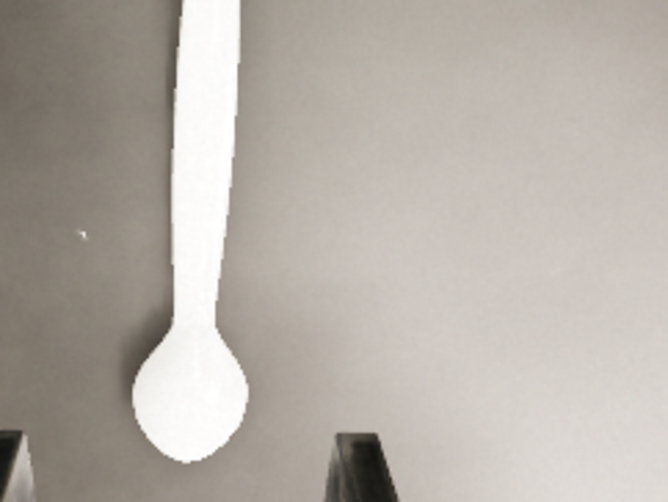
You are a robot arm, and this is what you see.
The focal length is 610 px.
Operator: What's the camera's distance to the white spoon near 178,379? (Unit: cm)
Robot: 15.6 centimetres
Operator: How far does the camera sit from point 205,373? (Unit: cm)
Robot: 15.8 centimetres
Operator: Tell me the distance from the viewpoint to point 484,426. (Unit: cm)
Robot: 20.2 centimetres
Operator: Depth order question: does point 62,211 come after point 64,395 going away from the camera? Return a boolean.
Robot: false
